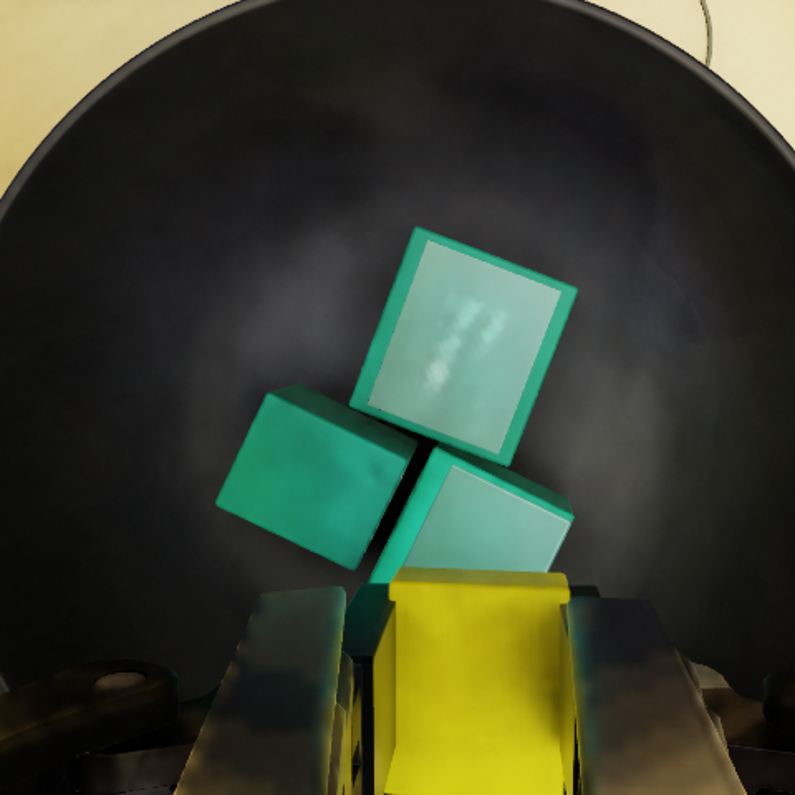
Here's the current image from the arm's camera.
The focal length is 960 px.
Which way should I jog the tool to line it up with the plain teal block located at (325, 497), left or right?
Left.
How far is it from the fingertips to the large teal block located at (467, 320)?
7.1 cm.
How far ahead of your fingertips is the plain teal block located at (325, 497), counting only the way the gripper faces?
4.2 cm.
